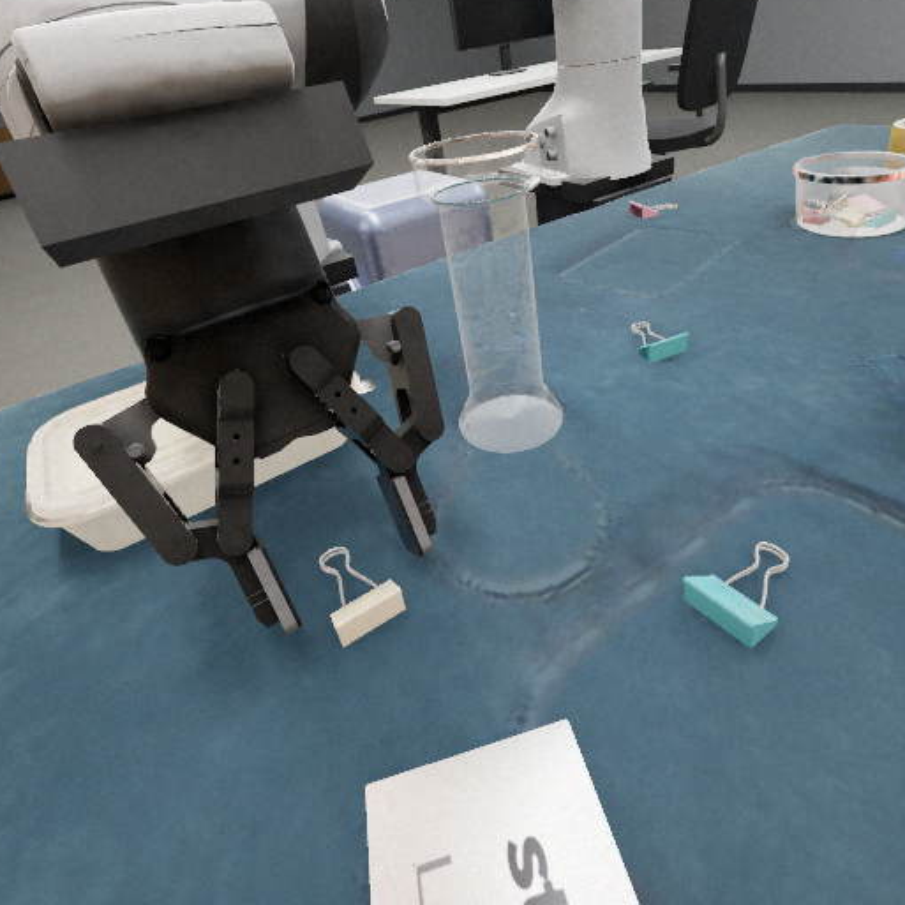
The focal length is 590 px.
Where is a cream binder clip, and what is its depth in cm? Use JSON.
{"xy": [381, 609], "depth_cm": 25.8}
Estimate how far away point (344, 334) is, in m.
0.243
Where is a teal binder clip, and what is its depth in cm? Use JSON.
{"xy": [734, 607], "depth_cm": 23.0}
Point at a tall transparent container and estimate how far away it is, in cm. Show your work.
Location: (496, 321)
Opposite edges: (474, 134), (499, 451)
Span in the image = sqrt((499 - 474)^2 + (451 - 134)^2) = 318 px
Actual span: about 17.6 cm
Depth = focal length * actual span / span in the image = 590 * 17.6 / 318 = 32.7 cm
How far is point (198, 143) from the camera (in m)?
0.159
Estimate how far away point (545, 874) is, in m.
0.140
